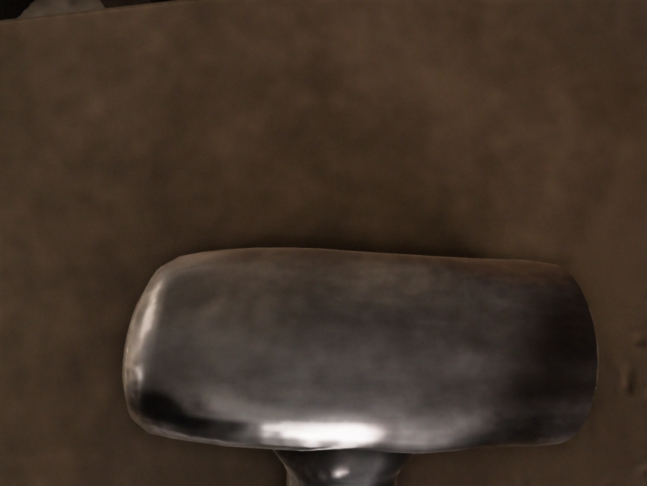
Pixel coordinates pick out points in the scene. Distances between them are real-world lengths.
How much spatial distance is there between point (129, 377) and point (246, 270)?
0.086ft

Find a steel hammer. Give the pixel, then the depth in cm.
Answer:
(319,359), 6.9 cm

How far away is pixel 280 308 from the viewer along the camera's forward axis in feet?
0.232

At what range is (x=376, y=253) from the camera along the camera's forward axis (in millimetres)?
79

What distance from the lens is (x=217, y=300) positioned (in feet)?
0.238

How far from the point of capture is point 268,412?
0.229ft

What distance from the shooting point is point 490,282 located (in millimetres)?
75

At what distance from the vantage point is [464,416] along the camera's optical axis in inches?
2.77

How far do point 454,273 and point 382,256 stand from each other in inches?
0.47

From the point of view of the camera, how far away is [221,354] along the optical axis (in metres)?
0.071

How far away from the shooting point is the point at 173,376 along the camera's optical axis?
7.2cm

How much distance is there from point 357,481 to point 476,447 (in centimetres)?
2.1

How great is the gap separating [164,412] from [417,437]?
4.1 centimetres

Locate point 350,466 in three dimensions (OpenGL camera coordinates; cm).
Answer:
(0.4, -3.5, -7.2)

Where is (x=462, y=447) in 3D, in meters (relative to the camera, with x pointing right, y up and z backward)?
(0.023, -0.033, -0.074)
